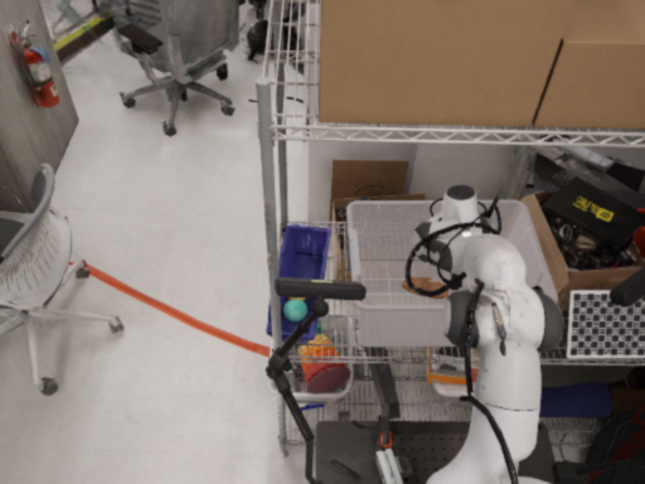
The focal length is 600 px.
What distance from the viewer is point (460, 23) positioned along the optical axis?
3.220 feet

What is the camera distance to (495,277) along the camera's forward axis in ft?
3.70

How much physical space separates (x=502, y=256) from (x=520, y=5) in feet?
1.43

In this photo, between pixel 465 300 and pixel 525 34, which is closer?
pixel 525 34

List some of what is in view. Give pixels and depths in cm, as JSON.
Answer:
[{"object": "flat black box", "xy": [578, 193], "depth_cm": 183.8}, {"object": "green ball", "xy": [297, 313], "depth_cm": 176.8}]

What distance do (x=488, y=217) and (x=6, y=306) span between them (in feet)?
5.42

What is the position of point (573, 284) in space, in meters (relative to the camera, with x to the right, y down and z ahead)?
(0.724, 0.122, 1.742)

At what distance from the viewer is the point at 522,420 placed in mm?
1000

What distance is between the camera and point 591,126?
44.88 inches

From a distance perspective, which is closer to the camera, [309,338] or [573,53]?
[573,53]

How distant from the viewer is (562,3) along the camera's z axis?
3.134 feet

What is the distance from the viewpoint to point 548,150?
87.67 inches

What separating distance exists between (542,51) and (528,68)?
0.122 feet

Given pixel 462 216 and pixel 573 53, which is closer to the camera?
pixel 573 53

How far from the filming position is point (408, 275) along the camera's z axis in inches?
51.96

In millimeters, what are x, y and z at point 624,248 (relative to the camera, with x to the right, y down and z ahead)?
(853, 20, 1711)

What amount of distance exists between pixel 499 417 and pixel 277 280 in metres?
0.46

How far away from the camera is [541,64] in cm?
104.0
